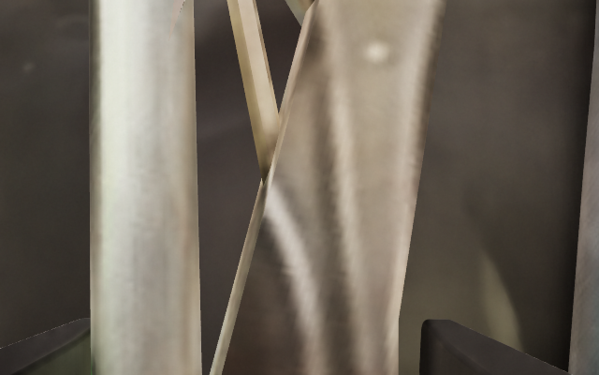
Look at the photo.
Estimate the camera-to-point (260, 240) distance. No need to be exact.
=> 8 centimetres
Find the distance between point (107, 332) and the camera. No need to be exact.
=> 8 centimetres
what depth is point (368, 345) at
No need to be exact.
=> 8 centimetres
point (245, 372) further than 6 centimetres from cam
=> yes
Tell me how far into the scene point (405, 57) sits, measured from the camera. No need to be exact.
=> 9 centimetres
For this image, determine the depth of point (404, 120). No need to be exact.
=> 9 centimetres
